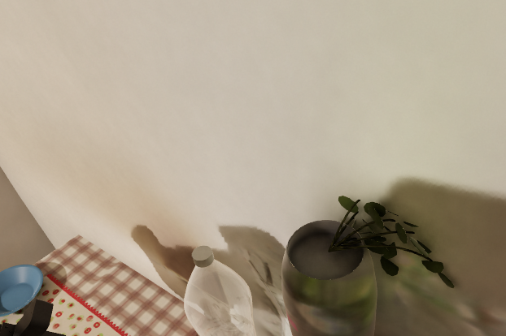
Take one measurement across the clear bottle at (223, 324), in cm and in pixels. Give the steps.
Physical size: about 9.5 cm
Endpoints: (198, 334), (252, 315)
Size in pixels = sqrt((252 - 198)^2 + (334 - 315)^2) = 57 px
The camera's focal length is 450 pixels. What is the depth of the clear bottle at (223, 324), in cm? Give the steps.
Distance from the camera = focal length * physical size / size in pixels = 450 * 9.5 / 57 = 75.0 cm
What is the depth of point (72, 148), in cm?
90.9
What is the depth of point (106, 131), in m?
0.75
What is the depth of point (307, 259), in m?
0.48
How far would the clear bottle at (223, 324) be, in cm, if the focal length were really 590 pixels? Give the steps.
Distance from the camera = focal length * physical size / size in pixels = 590 * 9.5 / 57 = 98.3 cm
